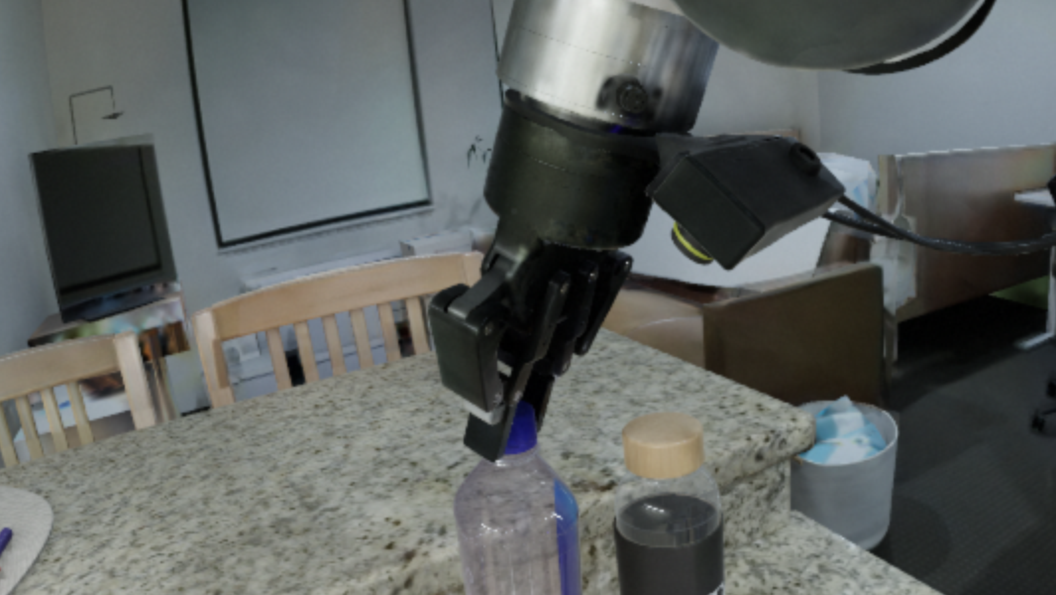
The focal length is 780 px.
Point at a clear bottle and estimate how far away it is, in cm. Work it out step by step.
Pixel: (520, 494)
Edge pixels: (463, 583), (582, 566)
Span in pixels = √((582 − 463)² + (583 − 566)²) = 120 px
Real span ≈ 6.6 cm
Distance = focal length × real span ÷ span in pixels = 780 × 6.6 ÷ 120 = 42.9 cm
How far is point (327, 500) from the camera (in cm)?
66.4
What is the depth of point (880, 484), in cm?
201.6
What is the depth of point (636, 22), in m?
0.262
